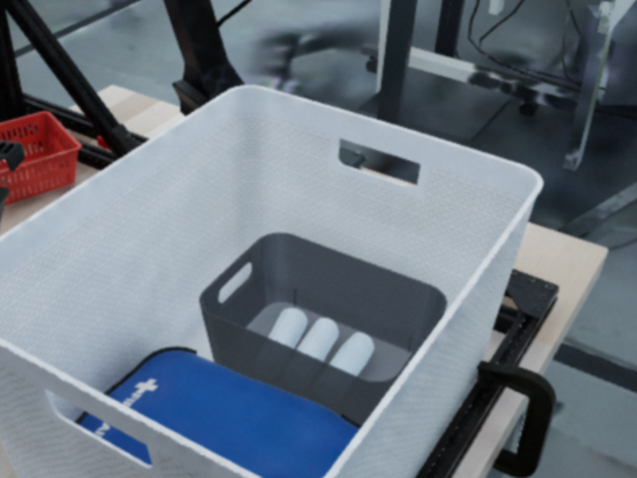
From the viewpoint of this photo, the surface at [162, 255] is seventy-three centimetres away.
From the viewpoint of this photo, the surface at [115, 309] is sixty-nine centimetres away.
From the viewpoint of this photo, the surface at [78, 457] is fifty-two centimetres away.
